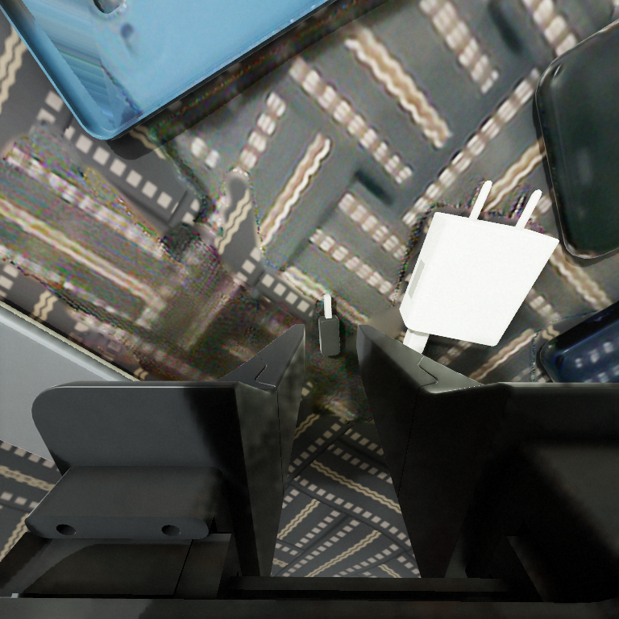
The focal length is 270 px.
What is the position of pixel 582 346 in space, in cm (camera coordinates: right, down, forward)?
(14.2, 1.9, 14.2)

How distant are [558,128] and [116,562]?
178 millimetres

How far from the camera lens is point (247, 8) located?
0.327 ft

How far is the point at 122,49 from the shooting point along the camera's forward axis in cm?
10.5

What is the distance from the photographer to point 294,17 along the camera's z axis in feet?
0.329

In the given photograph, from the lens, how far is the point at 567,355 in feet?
0.472

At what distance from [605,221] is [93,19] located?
0.225m

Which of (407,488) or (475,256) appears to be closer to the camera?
(407,488)

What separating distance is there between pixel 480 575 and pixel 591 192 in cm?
15.1

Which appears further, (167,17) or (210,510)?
(167,17)

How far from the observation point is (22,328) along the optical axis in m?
0.134

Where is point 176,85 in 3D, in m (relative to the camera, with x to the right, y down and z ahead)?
(-0.054, -0.090, 0.110)

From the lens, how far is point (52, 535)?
3.7cm

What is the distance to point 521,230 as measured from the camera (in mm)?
120

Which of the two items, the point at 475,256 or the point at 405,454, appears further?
the point at 475,256

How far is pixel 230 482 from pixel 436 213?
0.132 metres

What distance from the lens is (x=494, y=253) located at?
115mm
